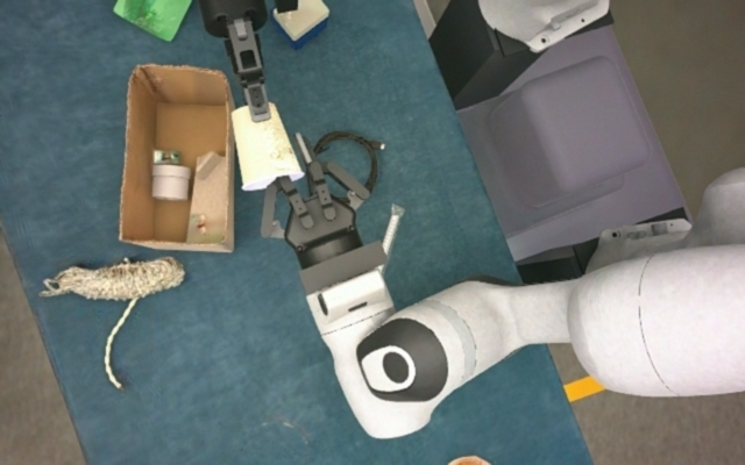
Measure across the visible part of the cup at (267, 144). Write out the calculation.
Real size ≈ 5.8 cm
Opposite edges: (237, 149), (289, 142)
Size in the image = √((289 − 237)² + (149 − 142)²) = 52 px
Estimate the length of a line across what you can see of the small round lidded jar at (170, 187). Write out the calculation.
Real size ≈ 5.0 cm
Opposite edges: (152, 186), (188, 189)
Size in the image = √((188 − 152)² + (189 − 186)²) = 36 px
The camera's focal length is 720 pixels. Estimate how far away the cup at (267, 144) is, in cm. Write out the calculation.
Depth = focal length × real size ÷ size in the image = 720 × 5.8 ÷ 52 = 80.3 cm
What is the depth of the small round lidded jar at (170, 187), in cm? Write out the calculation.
Depth = focal length × real size ÷ size in the image = 720 × 5.0 ÷ 36 = 100.0 cm
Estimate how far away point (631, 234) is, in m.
1.133
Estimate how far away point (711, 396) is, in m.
1.963
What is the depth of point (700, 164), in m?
2.026
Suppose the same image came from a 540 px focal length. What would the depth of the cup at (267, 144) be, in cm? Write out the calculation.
Depth = focal length × real size ÷ size in the image = 540 × 5.8 ÷ 52 = 60.2 cm
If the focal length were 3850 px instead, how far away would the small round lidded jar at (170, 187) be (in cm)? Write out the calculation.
Depth = focal length × real size ÷ size in the image = 3850 × 5.0 ÷ 36 = 534.7 cm
